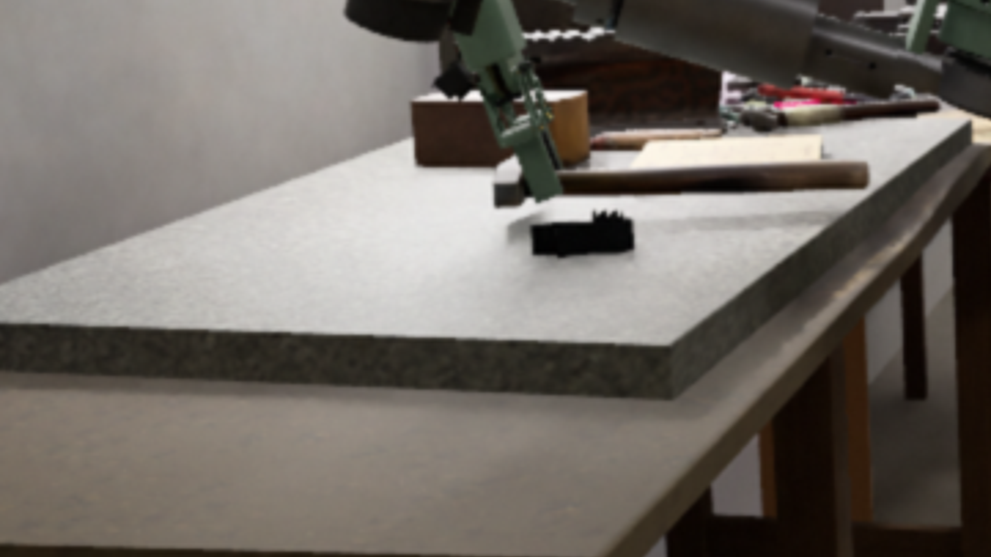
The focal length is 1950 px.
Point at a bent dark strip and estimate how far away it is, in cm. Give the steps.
Pixel: (566, 248)
Edges: (557, 240), (633, 231)
Span in the image = sqrt((633 - 557)**2 + (240 - 231)**2) = 77 px
Physical span ~ 5.6 cm
Depth = focal length * physical span / span in the image = 1950 * 5.6 / 77 = 141.8 cm
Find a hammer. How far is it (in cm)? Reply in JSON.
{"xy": [610, 187], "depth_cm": 153.7}
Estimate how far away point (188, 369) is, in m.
1.256
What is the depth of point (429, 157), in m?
1.884
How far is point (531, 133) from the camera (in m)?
1.493
